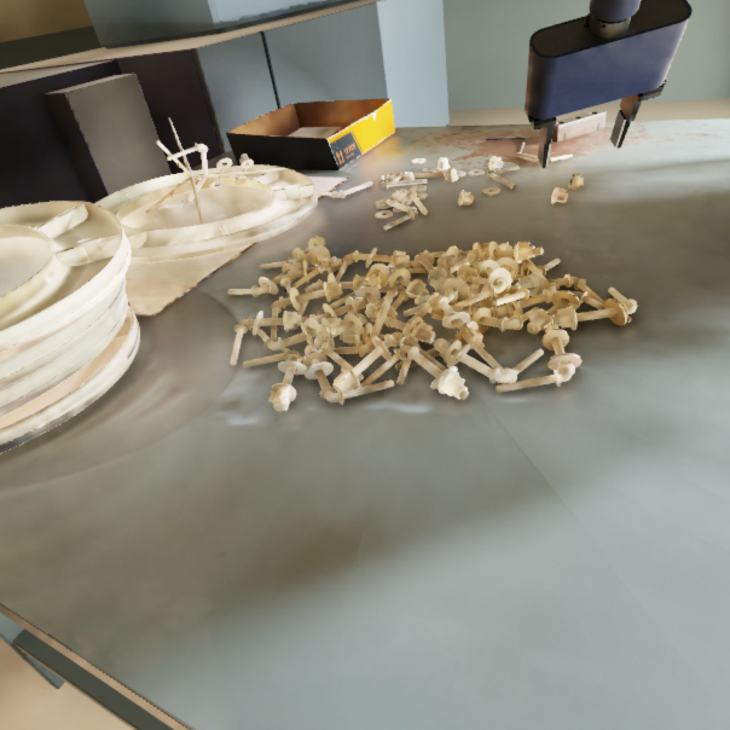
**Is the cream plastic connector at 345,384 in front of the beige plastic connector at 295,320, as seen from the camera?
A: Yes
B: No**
A

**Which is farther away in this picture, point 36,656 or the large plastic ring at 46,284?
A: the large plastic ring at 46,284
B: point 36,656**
B

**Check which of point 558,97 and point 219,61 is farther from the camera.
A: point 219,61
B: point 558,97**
A

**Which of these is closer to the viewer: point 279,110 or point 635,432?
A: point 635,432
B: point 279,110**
A

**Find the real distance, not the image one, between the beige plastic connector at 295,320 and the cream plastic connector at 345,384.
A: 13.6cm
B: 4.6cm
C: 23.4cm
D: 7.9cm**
A

